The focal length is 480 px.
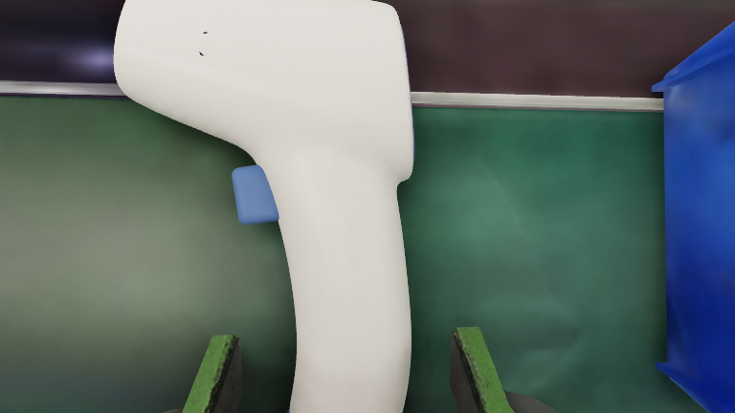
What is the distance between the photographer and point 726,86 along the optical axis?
13.8cm

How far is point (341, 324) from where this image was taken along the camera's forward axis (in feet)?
0.465

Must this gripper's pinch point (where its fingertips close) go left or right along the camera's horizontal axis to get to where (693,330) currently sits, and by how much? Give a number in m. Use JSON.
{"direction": "right", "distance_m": 0.114}

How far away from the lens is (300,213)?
0.463ft

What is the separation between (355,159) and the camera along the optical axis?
0.140 m

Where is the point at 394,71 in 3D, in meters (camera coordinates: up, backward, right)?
(0.038, -0.134, 0.008)

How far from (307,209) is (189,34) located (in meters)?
0.058

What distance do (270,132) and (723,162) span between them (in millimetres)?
133

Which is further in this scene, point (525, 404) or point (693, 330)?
point (693, 330)

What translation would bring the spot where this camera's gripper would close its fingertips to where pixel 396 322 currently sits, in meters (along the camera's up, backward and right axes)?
(0.011, 0.012, 0.016)

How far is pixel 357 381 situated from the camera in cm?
14.3

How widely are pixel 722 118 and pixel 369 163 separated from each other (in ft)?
0.343

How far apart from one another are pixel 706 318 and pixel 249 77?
0.158 meters

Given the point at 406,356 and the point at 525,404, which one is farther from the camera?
the point at 406,356

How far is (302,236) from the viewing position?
0.142 meters

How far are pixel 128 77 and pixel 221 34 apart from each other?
0.099ft

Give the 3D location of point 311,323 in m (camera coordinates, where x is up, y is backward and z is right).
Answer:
(-0.035, -0.144, -0.017)

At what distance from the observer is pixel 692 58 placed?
0.508ft

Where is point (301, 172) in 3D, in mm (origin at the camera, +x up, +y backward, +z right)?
(10, -139, -19)

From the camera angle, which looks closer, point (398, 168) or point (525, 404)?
point (525, 404)

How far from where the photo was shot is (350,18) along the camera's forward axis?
136 millimetres

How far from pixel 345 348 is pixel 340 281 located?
0.020 metres

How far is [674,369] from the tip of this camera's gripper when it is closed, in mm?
114

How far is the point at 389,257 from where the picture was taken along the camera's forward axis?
0.144 meters
